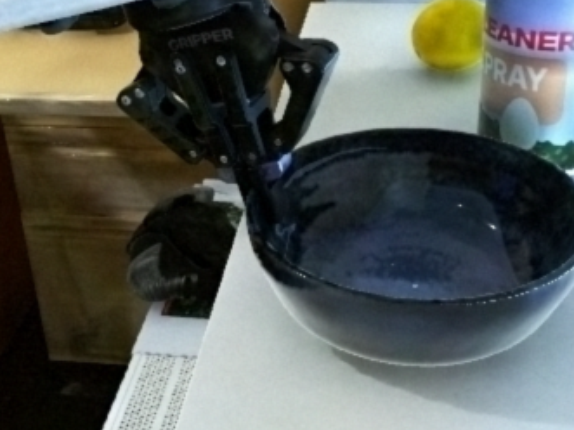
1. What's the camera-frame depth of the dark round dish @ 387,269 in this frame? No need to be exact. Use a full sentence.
The distance from the camera to the dark round dish @ 387,269 is 57 centimeters.
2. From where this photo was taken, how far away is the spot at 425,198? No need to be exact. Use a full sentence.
The spot at 425,198 has a depth from the camera of 61 centimeters.
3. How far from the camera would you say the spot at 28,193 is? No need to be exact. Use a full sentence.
Looking through the camera, the spot at 28,193 is about 144 centimeters away.
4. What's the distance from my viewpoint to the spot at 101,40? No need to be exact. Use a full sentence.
Looking through the camera, the spot at 101,40 is about 119 centimeters away.
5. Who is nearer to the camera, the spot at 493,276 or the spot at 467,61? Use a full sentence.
From the camera's viewpoint, the closer of the spot at 493,276 and the spot at 467,61 is the spot at 493,276.
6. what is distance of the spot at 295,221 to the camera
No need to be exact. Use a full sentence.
The spot at 295,221 has a depth from the camera of 58 centimeters.
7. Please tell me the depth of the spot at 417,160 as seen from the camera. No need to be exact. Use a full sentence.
In camera coordinates, the spot at 417,160 has a depth of 61 centimeters.
